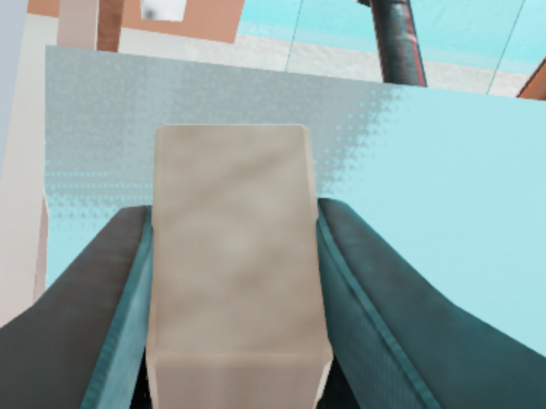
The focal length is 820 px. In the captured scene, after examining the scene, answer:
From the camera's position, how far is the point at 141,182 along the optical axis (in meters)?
0.369

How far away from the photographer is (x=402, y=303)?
0.076 metres

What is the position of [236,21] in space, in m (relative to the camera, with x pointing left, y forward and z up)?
(0.061, 1.380, 0.308)

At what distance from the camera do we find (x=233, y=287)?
9.2 cm

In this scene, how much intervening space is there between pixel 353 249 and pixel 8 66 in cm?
28.5

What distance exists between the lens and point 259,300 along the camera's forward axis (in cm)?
9.1

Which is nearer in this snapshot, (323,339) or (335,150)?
(323,339)

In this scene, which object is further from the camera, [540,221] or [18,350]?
[540,221]

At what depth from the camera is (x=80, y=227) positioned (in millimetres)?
345

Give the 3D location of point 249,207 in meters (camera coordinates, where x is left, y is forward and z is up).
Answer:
(0.003, 0.098, 0.000)

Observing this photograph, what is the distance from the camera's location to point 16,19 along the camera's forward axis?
1.169 ft

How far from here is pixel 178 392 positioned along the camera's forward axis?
0.303 feet

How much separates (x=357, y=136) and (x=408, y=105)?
4.3 centimetres

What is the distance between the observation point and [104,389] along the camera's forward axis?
59mm

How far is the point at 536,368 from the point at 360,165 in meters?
0.354

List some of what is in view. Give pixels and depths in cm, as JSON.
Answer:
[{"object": "brown wooden stick", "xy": [226, 387], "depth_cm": 9.2}]

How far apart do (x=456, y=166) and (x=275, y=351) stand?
361 mm

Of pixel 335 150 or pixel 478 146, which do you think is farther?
pixel 478 146
